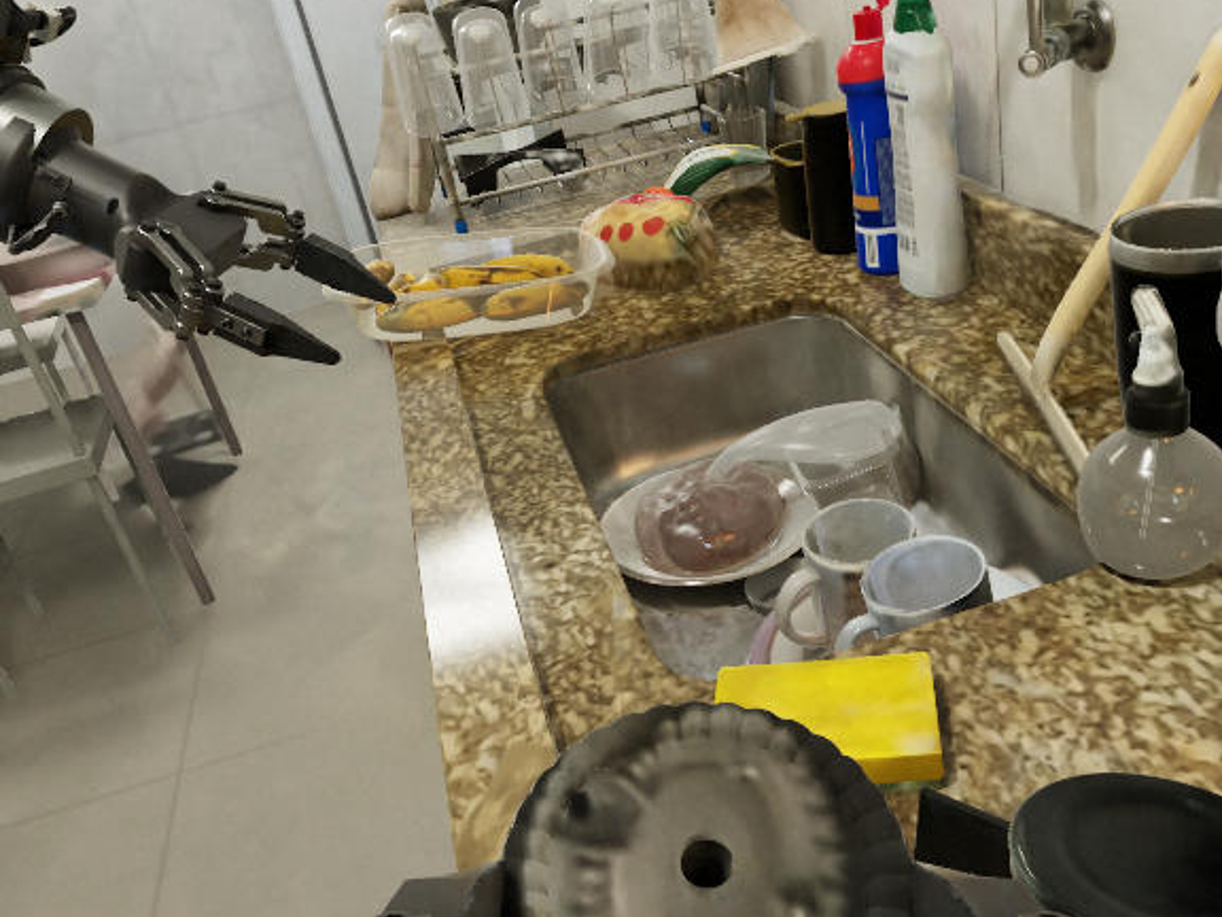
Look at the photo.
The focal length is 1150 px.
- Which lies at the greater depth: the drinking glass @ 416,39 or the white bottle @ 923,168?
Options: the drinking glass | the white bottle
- the drinking glass
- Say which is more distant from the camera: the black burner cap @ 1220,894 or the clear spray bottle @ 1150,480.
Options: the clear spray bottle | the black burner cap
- the clear spray bottle
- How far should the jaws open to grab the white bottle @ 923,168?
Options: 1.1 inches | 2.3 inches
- 2.3 inches
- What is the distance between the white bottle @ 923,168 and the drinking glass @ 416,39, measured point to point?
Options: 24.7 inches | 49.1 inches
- 24.7 inches
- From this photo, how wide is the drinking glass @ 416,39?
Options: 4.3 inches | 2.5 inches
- 2.5 inches
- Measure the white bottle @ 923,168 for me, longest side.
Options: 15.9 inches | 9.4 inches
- 9.4 inches
